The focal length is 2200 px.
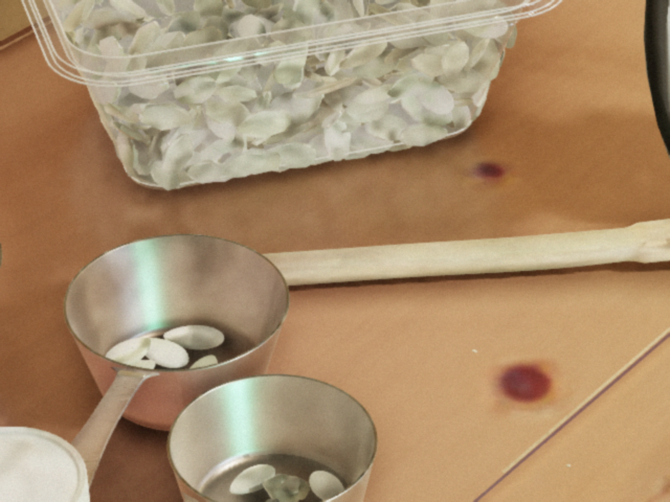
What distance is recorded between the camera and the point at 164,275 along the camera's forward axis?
72.0 centimetres

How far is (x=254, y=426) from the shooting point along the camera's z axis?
26.44 inches

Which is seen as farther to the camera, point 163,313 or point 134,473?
point 163,313

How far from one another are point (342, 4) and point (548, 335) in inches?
6.23

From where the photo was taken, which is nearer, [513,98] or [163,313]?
[163,313]

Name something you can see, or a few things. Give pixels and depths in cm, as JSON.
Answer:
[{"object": "wooden spoon", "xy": [607, 249], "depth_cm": 74.6}, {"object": "seed", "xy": [165, 357], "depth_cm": 70.9}]

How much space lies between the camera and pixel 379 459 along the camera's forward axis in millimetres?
678

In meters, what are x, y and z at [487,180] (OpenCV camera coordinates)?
(0.055, -0.026, 0.801)

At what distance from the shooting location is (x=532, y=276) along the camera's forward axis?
0.753 m

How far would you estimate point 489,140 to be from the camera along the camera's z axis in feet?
2.696

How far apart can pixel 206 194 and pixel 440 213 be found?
8.5 cm

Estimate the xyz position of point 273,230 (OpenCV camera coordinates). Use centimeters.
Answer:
(-2.2, -0.7, 77.6)

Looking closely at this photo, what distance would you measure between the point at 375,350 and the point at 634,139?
0.159 meters

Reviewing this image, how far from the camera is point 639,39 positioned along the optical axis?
88.1cm

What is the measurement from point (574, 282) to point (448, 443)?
9.5 cm

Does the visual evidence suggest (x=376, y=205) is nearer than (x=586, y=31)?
Yes

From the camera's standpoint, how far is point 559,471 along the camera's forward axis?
673mm

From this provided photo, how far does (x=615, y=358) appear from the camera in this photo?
0.717 metres
